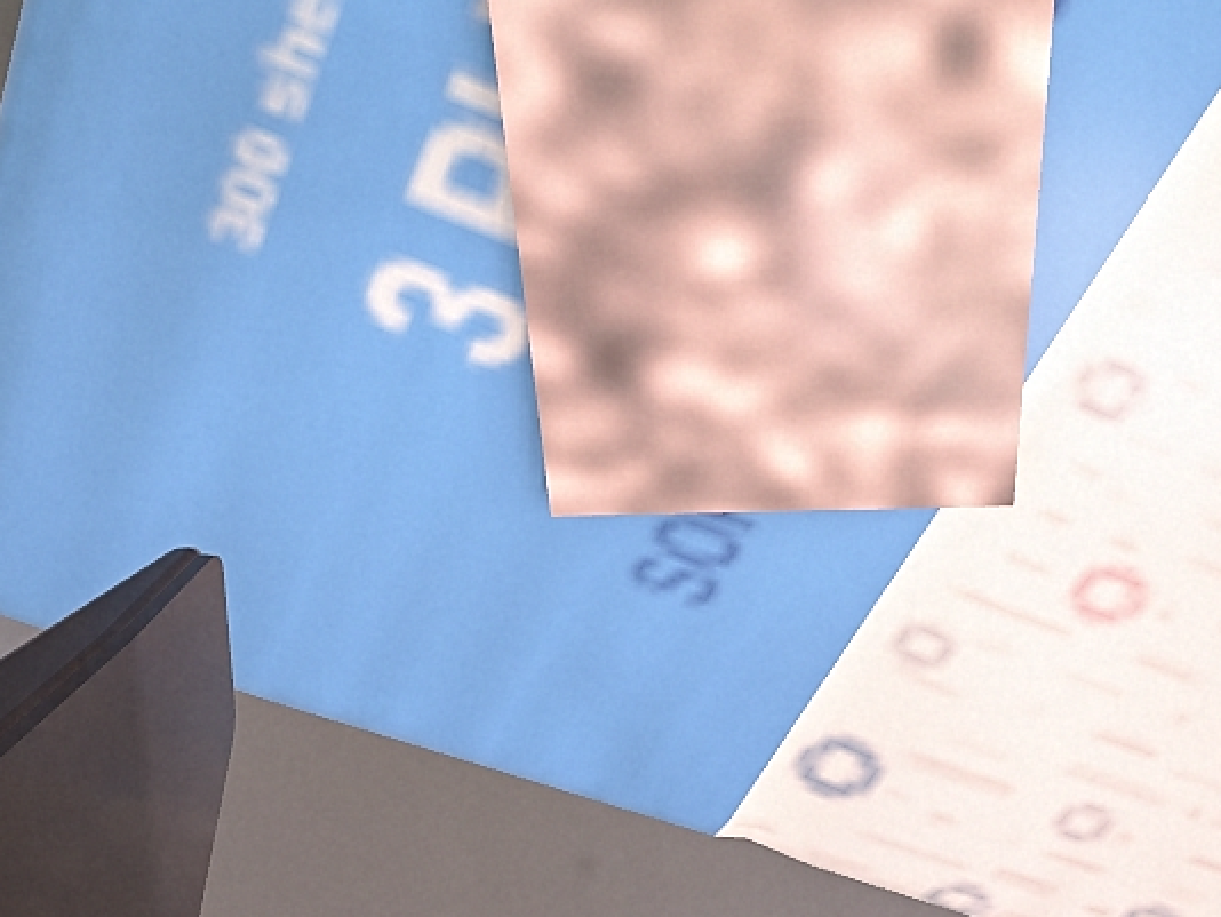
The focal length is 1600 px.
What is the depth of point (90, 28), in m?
0.13
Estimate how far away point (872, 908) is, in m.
0.33
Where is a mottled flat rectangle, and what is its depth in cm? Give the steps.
Pixel: (719, 236)
Edge pixels: (512, 203), (1037, 198)
Apparent span = sqrt((1037 - 512)^2 + (203 - 198)^2) = 525 px
True span ≈ 4.6 cm
Distance = focal length * true span / apparent span = 1600 * 4.6 / 525 = 14.0 cm
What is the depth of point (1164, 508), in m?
0.16
